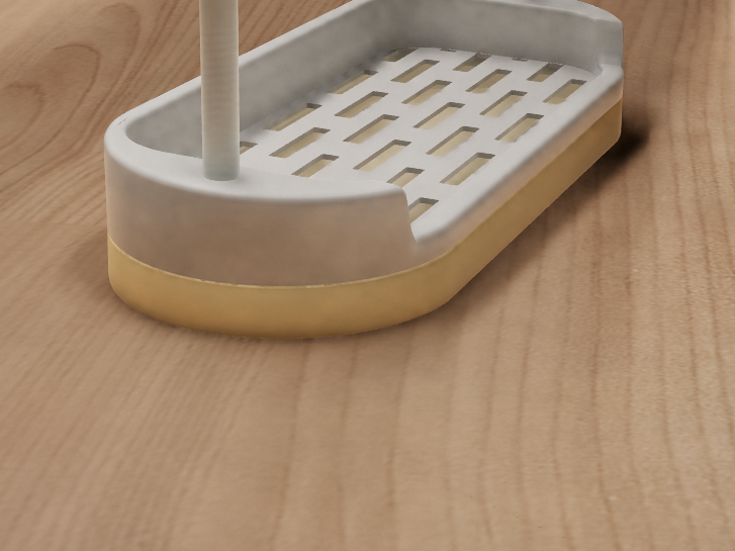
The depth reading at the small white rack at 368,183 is 31.1 cm.
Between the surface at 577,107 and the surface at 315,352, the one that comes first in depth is the surface at 315,352.
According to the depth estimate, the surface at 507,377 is 29.8 cm from the camera.
